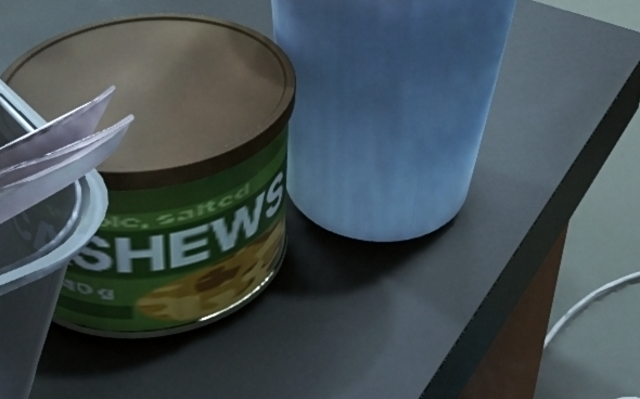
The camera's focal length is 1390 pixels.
1. Estimate the camera's range to point (358, 76). Report lengths in cm.
45.6 centimetres
2. Estimate the camera's range to point (74, 41). Report lengths in cm.
47.5 centimetres
3. Estimate the camera's range to point (323, 165). Report lengths in cm.
49.0 centimetres
4. Estimate the camera's range to point (431, 171). Report lengths in cm.
48.7 centimetres
5. Estimate the camera's range to point (305, 164). Report lengths in cm.
49.7 centimetres
6. Estimate the camera's range to point (149, 377). Report lengths in cm.
45.2 centimetres
7. From the camera, how far is point (288, 54), in cm?
47.3 centimetres
8. What is the true 3D distance from point (431, 171) to point (74, 41), in cm?
13.2 centimetres
